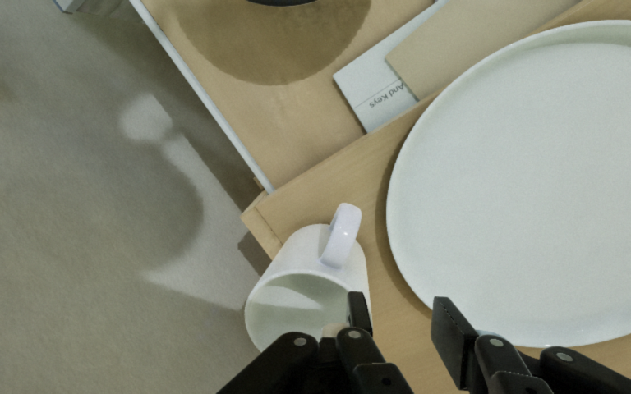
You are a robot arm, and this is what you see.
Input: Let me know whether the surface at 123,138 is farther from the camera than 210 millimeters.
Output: Yes
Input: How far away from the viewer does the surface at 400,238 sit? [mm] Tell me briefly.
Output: Estimated at 298 millimeters.
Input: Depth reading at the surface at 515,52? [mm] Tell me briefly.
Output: I'd estimate 233 millimeters.
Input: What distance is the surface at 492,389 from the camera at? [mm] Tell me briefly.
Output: Its depth is about 92 millimeters.
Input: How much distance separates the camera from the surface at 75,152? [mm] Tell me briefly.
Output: 326 millimeters.
